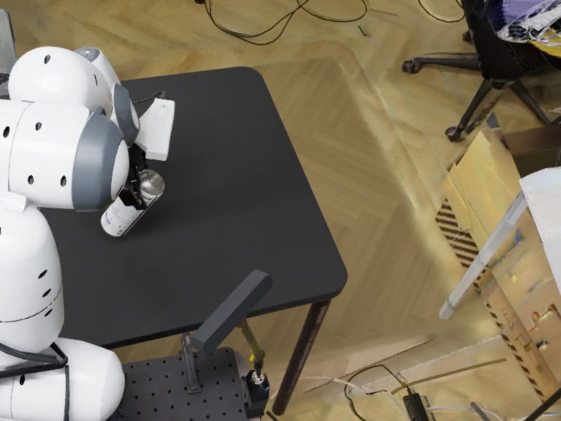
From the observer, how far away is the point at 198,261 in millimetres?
1578

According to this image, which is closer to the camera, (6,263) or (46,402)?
(6,263)

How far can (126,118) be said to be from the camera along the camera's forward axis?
1.175 metres

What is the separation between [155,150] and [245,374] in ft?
1.514

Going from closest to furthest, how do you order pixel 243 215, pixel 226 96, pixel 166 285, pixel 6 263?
1. pixel 6 263
2. pixel 166 285
3. pixel 243 215
4. pixel 226 96

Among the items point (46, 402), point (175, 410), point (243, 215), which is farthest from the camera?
point (243, 215)

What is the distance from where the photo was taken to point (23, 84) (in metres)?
0.840

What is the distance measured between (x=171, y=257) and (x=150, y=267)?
0.164 feet

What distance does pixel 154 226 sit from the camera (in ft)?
5.288

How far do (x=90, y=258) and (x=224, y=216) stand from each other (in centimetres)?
30.1

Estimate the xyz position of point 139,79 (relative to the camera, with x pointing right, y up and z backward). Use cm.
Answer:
(-34.7, 32.3, -186.1)

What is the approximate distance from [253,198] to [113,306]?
0.402 meters

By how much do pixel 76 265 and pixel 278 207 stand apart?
0.457m

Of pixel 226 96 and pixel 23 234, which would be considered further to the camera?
pixel 226 96

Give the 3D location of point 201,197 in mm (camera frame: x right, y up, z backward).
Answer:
(-174, 28, -1676)

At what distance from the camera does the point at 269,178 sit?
1737 millimetres

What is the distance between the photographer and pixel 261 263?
1.598 metres

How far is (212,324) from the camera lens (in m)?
1.202

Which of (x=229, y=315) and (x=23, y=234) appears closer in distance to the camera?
(x=23, y=234)

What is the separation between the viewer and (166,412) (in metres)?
1.356

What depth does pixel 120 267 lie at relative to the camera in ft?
5.058

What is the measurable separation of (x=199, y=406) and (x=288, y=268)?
36.5 centimetres

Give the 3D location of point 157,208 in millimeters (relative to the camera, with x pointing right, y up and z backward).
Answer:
(-268, 4, -1641)
